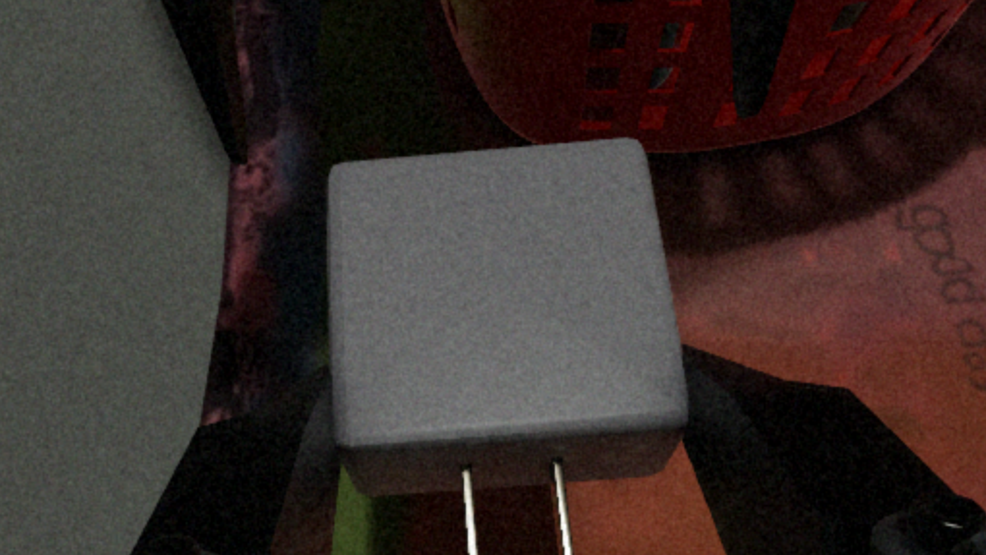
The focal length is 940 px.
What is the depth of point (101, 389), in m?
0.55
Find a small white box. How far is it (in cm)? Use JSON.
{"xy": [455, 335], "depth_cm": 12.7}
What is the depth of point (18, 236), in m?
0.60
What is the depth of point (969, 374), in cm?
25.2
